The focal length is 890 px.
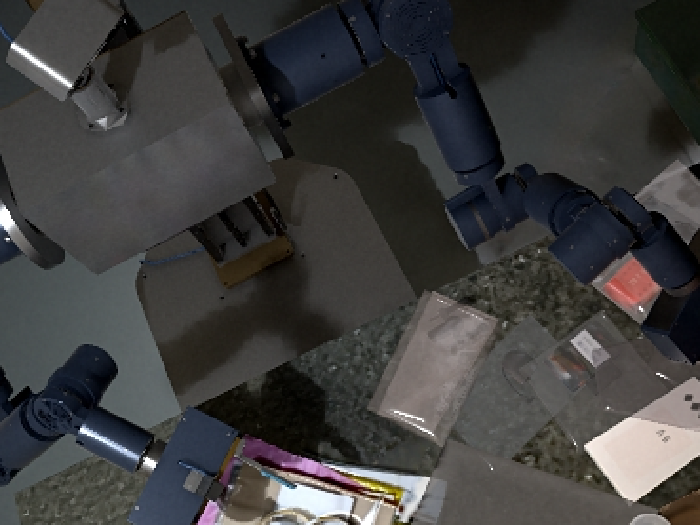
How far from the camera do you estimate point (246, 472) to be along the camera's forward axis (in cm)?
127.9

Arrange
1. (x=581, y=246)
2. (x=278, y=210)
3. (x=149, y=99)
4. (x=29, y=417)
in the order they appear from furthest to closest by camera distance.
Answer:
1. (x=278, y=210)
2. (x=29, y=417)
3. (x=149, y=99)
4. (x=581, y=246)

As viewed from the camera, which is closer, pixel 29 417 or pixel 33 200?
pixel 33 200

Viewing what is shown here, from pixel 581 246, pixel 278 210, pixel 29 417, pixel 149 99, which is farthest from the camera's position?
pixel 278 210

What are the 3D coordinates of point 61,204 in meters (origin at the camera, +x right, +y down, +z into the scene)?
(-0.358, -0.072, 1.101)

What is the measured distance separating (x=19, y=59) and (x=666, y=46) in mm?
782

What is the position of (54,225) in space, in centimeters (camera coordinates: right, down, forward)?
(-37.6, -4.7, 112.8)

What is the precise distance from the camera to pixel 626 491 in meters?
1.174

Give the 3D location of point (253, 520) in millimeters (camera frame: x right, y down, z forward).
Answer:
(-136, 364, 1247)

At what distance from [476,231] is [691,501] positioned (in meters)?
0.455

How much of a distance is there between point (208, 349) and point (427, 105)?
0.870 m

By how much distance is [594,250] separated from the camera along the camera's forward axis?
103.0 centimetres

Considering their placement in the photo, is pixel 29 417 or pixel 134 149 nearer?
pixel 134 149

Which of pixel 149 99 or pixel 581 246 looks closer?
pixel 581 246

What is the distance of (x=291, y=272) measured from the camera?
1.885m

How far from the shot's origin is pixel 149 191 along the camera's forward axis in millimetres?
1154

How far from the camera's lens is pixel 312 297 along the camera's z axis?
1.853 meters

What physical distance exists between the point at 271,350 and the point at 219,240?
0.842ft

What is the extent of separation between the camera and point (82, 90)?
104.5 centimetres

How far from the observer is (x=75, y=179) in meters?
1.084

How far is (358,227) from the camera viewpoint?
189.5cm

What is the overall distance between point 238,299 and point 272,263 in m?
0.106

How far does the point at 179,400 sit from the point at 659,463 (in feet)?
3.265
